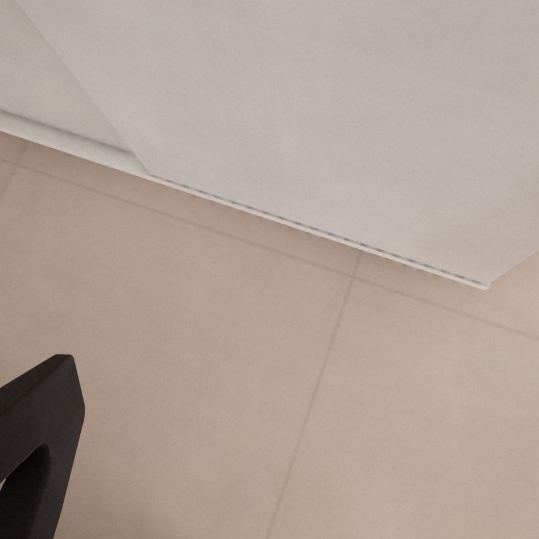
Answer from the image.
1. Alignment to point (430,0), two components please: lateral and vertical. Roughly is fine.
0.04 m to the right; 0.03 m up
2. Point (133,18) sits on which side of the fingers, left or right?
left
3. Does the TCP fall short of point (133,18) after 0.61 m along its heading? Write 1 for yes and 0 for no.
0
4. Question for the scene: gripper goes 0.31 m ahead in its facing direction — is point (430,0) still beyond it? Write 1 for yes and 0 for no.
0
